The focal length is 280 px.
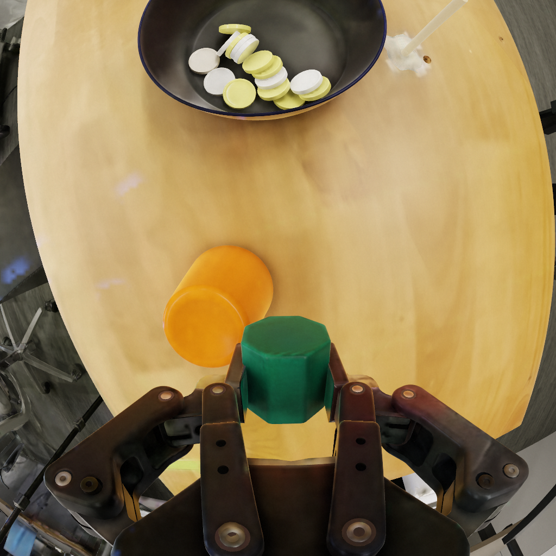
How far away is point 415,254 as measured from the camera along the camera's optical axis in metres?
0.23

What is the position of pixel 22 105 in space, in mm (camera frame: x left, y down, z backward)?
(306, -207, -187)

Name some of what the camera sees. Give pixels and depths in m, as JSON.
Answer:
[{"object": "orange cup", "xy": [198, 333], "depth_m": 0.163}, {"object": "green block", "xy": [273, 342], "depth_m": 0.112}, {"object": "yellow disc", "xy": [235, 89], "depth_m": 0.185}, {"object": "white coin", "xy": [267, 82], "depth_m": 0.179}]

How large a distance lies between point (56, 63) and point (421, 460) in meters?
0.44

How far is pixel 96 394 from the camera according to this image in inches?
48.31

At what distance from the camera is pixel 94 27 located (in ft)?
0.55

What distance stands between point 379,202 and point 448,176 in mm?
75

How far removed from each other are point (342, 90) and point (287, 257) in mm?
138

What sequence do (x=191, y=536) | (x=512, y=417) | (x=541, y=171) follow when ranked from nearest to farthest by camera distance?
(x=191, y=536) → (x=541, y=171) → (x=512, y=417)

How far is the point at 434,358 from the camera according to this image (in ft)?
0.85

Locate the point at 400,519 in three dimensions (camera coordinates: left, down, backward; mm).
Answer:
(-28, 55, -43)

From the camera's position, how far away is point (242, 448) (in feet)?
0.21

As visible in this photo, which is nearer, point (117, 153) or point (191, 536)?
point (191, 536)

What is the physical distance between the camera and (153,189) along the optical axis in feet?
0.72

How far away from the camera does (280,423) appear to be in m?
0.11

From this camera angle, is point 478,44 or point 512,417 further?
point 512,417

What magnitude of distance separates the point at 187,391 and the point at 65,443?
1.771 feet

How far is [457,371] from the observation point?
26.4 cm
